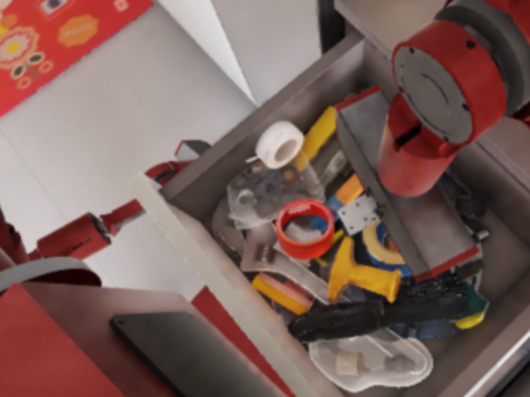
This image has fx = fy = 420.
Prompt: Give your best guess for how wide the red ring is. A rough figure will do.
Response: approx. 7cm

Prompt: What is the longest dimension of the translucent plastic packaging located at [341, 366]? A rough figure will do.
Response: approx. 13cm

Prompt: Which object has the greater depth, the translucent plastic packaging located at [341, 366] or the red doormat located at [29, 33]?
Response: the red doormat

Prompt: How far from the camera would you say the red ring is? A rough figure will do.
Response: approx. 51cm

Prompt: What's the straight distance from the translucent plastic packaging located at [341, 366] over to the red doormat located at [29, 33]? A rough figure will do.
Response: approx. 180cm

